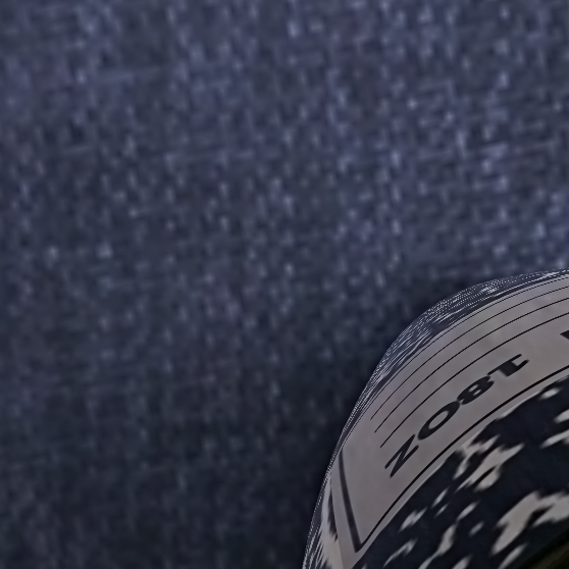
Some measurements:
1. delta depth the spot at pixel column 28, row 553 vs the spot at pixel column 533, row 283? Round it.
0.08m
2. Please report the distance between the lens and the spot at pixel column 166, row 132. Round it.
0.23m
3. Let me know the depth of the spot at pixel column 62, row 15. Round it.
0.23m
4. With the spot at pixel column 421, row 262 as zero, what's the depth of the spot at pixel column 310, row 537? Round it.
-0.08m
